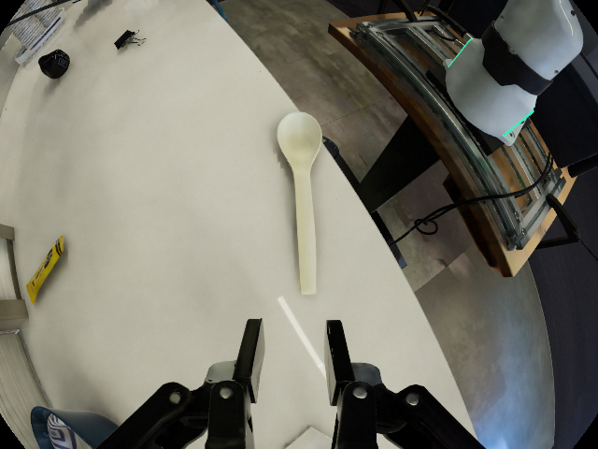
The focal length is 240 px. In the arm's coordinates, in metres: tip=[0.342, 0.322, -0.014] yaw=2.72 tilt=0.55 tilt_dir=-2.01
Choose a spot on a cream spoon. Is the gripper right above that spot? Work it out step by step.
Cream spoon: pixel (302, 136)
Spot straight below the gripper: (294, 311)
Offset right in the image ≈ 0.006 m
Offset up in the image ≈ 0.141 m
Image right, in the arm's axes = (cos(yaw), sin(yaw)) = (cos(2.72), sin(2.72)) = (-0.912, 0.409)
Image up, in the arm's axes = (-sin(yaw), cos(yaw)) = (-0.409, -0.912)
Move = offset right · image right + offset up · image up = 0.006 · (-0.912, 0.409) + 0.141 · (-0.409, -0.912) = (-0.063, -0.126) m
Target = tip + move = (0.342, 0.322) + (-0.063, -0.126) = (0.279, 0.196) m
Distance to move = √((-0.063)² + (-0.126)²) = 0.141 m
Lined up (within 0.02 m)? 0.141 ≥ 0.02, so no
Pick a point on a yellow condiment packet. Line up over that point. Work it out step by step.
Yellow condiment packet: pixel (47, 262)
Spot straight below the gripper: (294, 311)
Offset right in the image ≈ -0.275 m
Offset up in the image ≈ 0.020 m
Image right, in the arm's axes = (cos(yaw), sin(yaw)) = (cos(2.72), sin(2.72)) = (-0.912, 0.409)
Image up, in the arm's axes = (-sin(yaw), cos(yaw)) = (-0.409, -0.912)
Move = offset right · image right + offset up · image up = -0.275 · (-0.912, 0.409) + 0.020 · (-0.409, -0.912) = (0.243, -0.131) m
Target = tip + move = (0.342, 0.322) + (0.243, -0.131) = (0.585, 0.191) m
Distance to move = √(0.243² + (-0.131)²) = 0.276 m
Lined up to begin with (within 0.02 m)? 0.276 ≥ 0.02, so no
